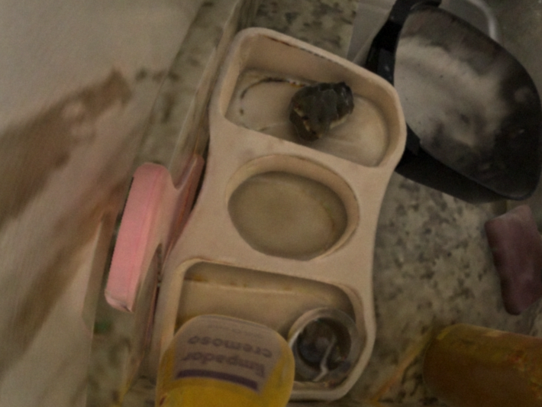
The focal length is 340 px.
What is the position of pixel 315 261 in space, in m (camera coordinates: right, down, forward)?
(0.029, 0.037, 0.213)

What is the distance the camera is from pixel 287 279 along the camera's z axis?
0.236m

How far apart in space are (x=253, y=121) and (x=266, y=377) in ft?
0.616

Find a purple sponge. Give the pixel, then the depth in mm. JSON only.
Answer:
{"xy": [509, 243], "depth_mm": 247}

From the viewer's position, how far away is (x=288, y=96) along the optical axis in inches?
10.42

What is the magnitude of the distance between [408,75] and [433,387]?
0.427 meters

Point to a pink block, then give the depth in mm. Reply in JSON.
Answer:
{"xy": [146, 204], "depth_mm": 115}

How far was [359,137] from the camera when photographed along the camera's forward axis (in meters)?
0.264

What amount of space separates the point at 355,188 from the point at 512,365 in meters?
0.154

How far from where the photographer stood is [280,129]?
0.847 feet

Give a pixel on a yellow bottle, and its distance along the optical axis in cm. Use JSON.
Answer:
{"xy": [224, 356], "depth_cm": 13.5}

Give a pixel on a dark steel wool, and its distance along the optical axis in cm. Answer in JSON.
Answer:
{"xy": [310, 117], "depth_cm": 24.0}

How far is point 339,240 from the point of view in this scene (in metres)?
0.241

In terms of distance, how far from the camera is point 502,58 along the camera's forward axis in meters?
0.362

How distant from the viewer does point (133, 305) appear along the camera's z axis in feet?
0.391

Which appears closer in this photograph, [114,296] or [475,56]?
[114,296]

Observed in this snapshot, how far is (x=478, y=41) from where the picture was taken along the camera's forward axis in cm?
36.3

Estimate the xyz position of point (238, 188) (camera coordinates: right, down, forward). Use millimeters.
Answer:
(-23, -11, 245)

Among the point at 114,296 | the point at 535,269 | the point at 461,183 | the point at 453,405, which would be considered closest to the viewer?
the point at 114,296

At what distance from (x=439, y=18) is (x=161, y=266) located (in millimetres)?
425

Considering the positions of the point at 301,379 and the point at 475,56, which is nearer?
the point at 301,379
